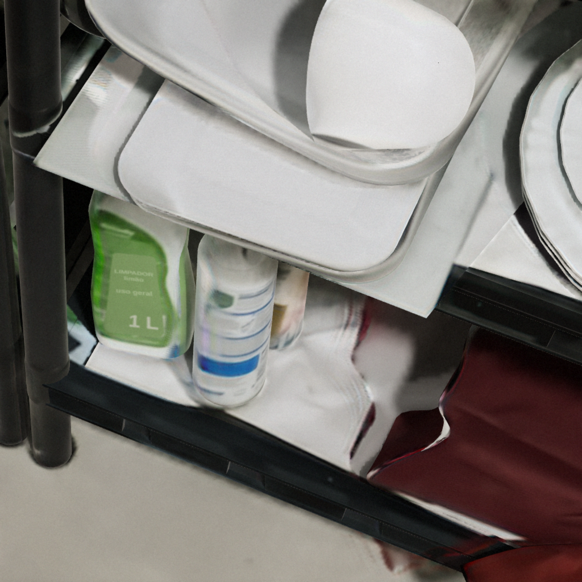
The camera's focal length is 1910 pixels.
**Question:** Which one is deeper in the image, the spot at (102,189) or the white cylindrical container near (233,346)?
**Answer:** the white cylindrical container near (233,346)

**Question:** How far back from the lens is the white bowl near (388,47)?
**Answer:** 1.15 meters

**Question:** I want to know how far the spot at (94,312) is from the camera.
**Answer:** 1.53 meters

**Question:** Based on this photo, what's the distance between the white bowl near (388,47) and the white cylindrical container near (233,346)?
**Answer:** 0.38 meters

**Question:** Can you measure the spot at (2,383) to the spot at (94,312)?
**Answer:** 0.12 meters

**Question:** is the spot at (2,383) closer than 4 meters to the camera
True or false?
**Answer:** true

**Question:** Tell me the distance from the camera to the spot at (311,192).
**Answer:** 1.24 meters

